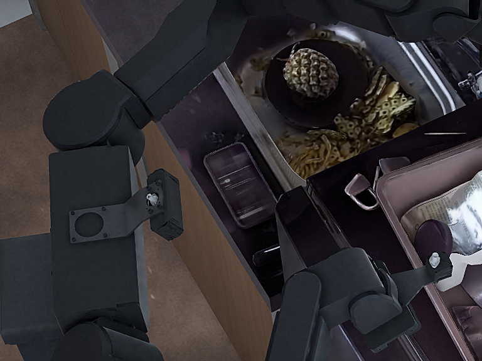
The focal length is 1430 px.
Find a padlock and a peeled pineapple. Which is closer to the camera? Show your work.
Padlock: pixel (355, 183), depth ≈ 212.2 cm
Peeled pineapple: pixel (322, 73), depth ≈ 271.0 cm
Depths: 212.2 < 271.0
Answer: padlock
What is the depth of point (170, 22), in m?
2.10
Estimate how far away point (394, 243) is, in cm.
207.4
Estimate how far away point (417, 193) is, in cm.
206.0
